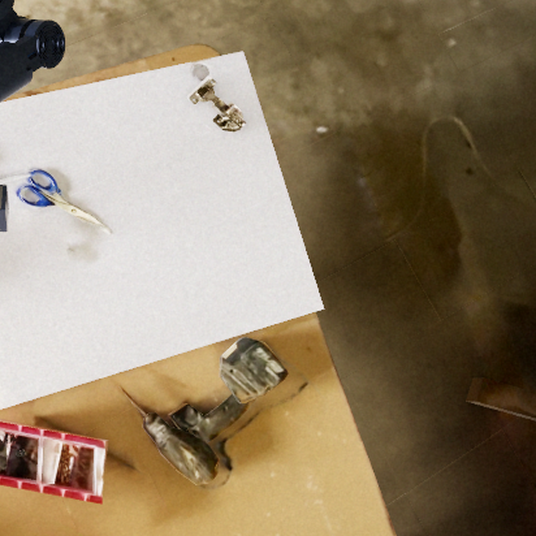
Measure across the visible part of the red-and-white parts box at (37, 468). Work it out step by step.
True span ~ 9.4 cm
Endpoints: (33, 491), (45, 428)
Apparent span = sqrt((45 - 33)**2 + (491 - 428)**2) = 64 px
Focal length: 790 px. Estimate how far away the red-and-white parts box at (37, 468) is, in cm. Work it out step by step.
Distance = focal length * true span / apparent span = 790 * 9.4 / 64 = 116.0 cm
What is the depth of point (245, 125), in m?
1.47
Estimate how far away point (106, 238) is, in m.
1.37
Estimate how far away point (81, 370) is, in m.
1.30
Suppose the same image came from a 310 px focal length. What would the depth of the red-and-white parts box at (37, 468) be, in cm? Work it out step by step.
Distance = focal length * true span / apparent span = 310 * 9.4 / 64 = 45.5 cm
